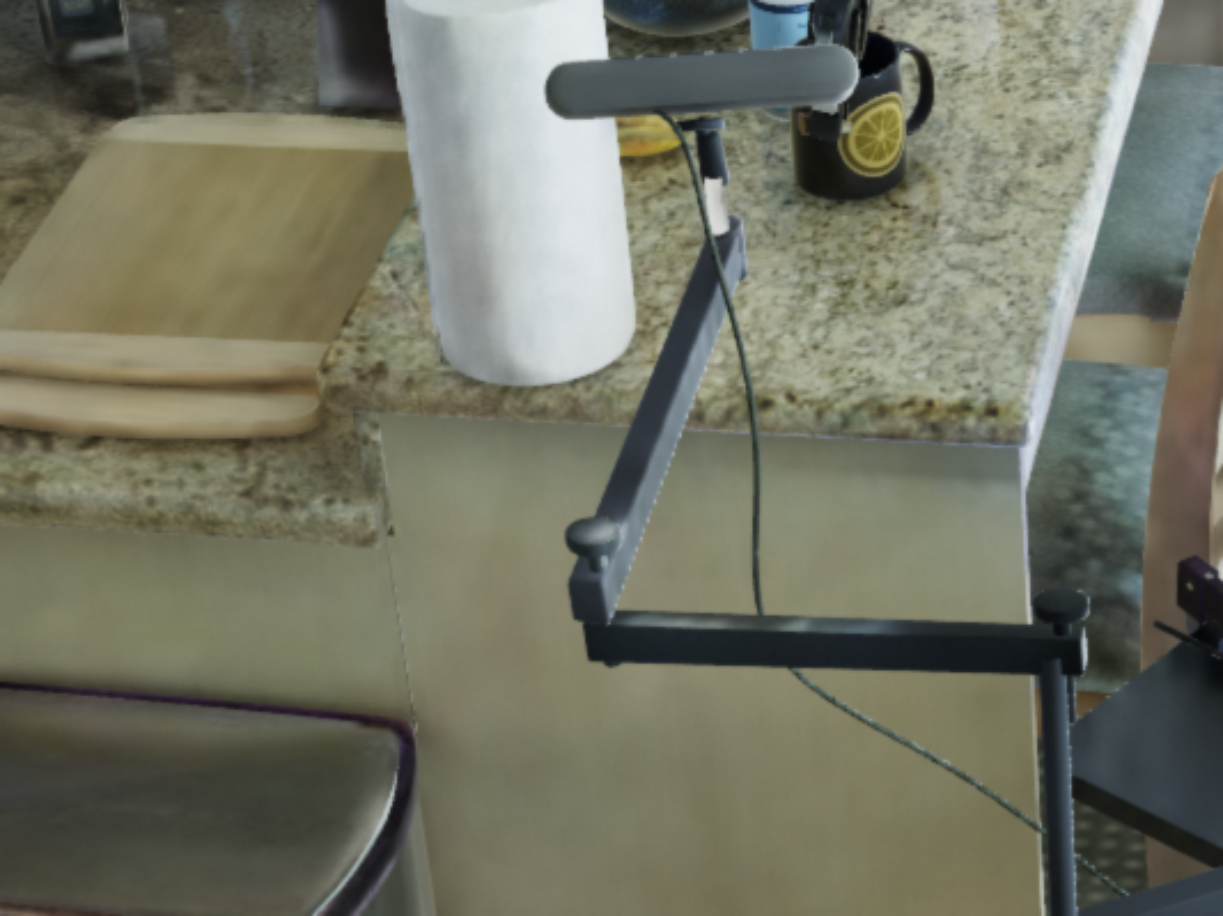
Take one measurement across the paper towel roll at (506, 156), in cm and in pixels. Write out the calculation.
Actual span: about 14.5 cm
Edge pixels: (410, 167), (616, 145)
Apparent span = sqrt((616 - 410)^2 + (167 - 145)^2) = 207 px
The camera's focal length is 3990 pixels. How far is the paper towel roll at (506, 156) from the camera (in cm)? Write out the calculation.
Depth = focal length * actual span / apparent span = 3990 * 14.5 / 207 = 279.5 cm
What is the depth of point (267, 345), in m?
2.93
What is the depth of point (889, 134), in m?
2.88
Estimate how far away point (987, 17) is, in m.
3.12
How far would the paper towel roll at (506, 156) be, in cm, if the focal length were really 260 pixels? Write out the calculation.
Depth = focal length * actual span / apparent span = 260 * 14.5 / 207 = 18.2 cm
